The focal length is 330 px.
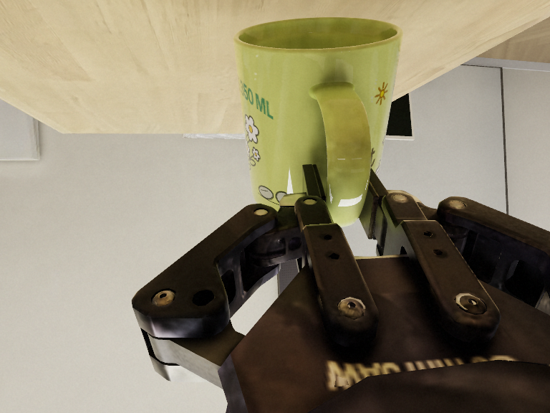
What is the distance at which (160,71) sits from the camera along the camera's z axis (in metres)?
0.340

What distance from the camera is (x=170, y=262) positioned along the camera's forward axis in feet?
5.011

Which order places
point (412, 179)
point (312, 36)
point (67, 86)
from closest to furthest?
1. point (312, 36)
2. point (67, 86)
3. point (412, 179)

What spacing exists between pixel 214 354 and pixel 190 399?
174.8 centimetres

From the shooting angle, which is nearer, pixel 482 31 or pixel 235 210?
pixel 482 31

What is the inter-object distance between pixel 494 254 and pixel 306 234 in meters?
0.068

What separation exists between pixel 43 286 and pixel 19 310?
0.126 meters

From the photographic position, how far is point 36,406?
138.5 cm

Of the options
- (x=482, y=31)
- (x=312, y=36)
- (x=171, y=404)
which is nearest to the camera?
(x=312, y=36)

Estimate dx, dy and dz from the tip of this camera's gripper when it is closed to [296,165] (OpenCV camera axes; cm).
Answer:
(-1.9, -0.9, 0.1)

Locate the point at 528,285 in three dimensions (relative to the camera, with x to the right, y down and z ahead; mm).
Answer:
(82, 26, 107)

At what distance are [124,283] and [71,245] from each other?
274 millimetres

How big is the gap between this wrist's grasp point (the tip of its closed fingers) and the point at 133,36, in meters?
0.218

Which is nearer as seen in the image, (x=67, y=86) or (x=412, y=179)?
(x=67, y=86)

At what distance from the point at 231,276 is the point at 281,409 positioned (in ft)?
0.168

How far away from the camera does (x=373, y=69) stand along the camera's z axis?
5.72 inches

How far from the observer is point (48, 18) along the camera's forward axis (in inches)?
9.41

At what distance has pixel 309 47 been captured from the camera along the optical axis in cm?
20.8

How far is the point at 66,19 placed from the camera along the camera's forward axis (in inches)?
9.49

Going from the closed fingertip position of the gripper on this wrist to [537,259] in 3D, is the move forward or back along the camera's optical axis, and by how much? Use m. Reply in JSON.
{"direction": "back", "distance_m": 0.072}

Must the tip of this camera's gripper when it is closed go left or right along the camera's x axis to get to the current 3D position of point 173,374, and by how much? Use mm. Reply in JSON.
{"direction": "left", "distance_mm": 58}

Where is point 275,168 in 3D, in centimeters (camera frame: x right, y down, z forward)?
(0.0, -2.0, 17.8)

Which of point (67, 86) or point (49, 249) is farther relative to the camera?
point (49, 249)

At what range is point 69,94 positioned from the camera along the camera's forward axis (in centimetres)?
39.2

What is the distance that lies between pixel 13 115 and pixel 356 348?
1.700m

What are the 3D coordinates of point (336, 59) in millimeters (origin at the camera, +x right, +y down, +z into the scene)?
(25, -61, 137)

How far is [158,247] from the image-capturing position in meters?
1.514
